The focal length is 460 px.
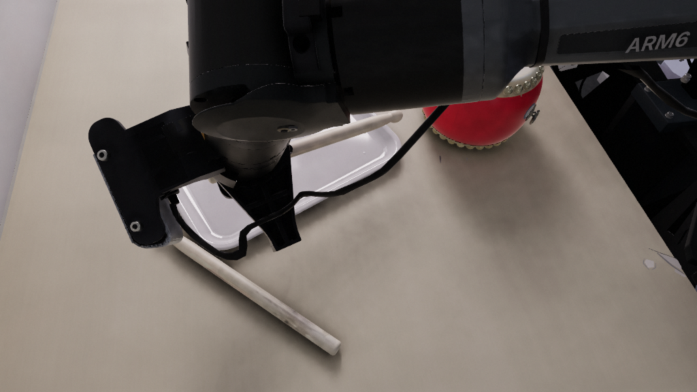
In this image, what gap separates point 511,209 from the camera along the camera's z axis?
0.531m

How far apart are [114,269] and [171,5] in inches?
17.39

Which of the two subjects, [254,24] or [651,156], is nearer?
[254,24]

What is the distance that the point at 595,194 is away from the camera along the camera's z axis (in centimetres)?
55.1

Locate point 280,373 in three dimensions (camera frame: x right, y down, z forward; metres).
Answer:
(-0.061, 0.158, 0.414)

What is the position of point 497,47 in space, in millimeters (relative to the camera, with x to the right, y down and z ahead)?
(52, -52, 161)

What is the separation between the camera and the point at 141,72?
62.3 cm

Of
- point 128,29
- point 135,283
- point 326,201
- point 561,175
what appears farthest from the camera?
point 128,29

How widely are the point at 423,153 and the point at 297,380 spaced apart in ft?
0.988

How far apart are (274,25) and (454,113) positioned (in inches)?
15.14

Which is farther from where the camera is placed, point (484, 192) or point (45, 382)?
point (484, 192)

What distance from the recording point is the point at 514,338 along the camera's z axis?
445 millimetres

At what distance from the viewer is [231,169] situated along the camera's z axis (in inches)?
11.94

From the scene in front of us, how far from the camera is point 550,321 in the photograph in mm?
457

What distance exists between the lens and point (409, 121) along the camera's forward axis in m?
0.600

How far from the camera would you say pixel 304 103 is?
17.5 centimetres

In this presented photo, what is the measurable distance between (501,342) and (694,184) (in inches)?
15.73
